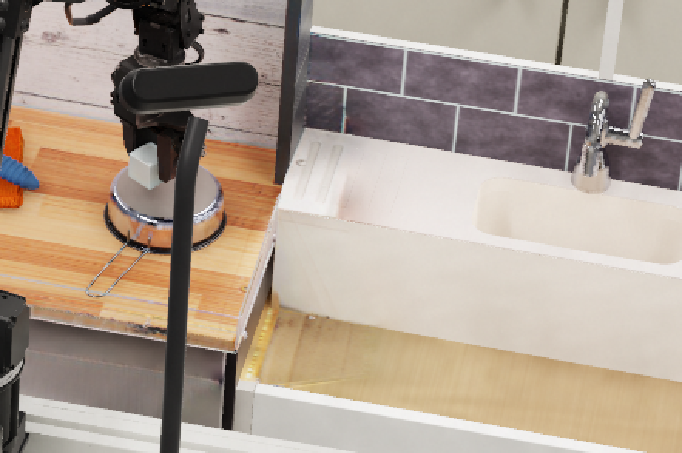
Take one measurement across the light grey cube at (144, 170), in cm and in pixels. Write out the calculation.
True size ≈ 3.2 cm
Edges: (140, 147), (147, 187)
Apparent size = √((147 − 140)² + (187 − 147)²) = 41 px
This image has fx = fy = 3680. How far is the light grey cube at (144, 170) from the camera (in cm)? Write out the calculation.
Distance from the camera = focal length × true size / apparent size = 3680 × 3.2 / 41 = 287.2 cm
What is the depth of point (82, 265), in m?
2.852
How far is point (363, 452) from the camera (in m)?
2.873
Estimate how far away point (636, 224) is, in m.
2.935
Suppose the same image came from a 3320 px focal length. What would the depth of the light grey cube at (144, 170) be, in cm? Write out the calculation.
Distance from the camera = focal length × true size / apparent size = 3320 × 3.2 / 41 = 259.1 cm
